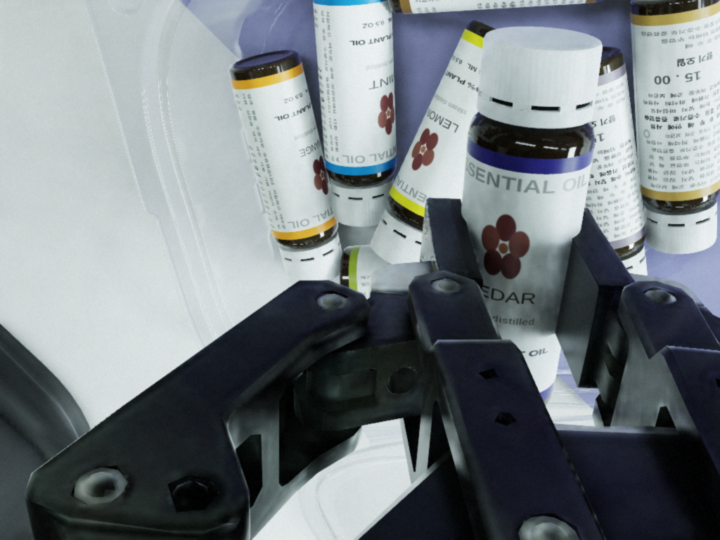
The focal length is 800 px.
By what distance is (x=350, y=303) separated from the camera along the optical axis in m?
0.122

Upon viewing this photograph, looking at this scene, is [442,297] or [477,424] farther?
[442,297]

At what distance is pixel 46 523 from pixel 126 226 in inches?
9.54

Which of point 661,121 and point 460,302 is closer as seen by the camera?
point 460,302

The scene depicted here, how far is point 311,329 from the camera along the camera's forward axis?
0.376 ft

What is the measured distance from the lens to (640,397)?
115 millimetres

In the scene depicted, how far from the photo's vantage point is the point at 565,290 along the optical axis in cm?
15.7

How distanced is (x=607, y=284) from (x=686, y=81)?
4.48 inches

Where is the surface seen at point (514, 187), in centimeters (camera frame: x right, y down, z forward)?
(2.8, -1.5, 14.6)

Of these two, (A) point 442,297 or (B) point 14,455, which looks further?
(B) point 14,455

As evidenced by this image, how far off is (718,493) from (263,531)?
0.320 m

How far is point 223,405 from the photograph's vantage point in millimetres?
98

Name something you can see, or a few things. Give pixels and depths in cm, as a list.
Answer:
- white bottle (287, 127): 25.4 cm

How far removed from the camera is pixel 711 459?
0.088 m

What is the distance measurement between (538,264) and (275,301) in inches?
2.24

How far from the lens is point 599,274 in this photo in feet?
0.461

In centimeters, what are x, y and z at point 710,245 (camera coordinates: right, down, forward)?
(11.0, -0.8, 24.9)

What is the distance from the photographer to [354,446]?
13.1cm
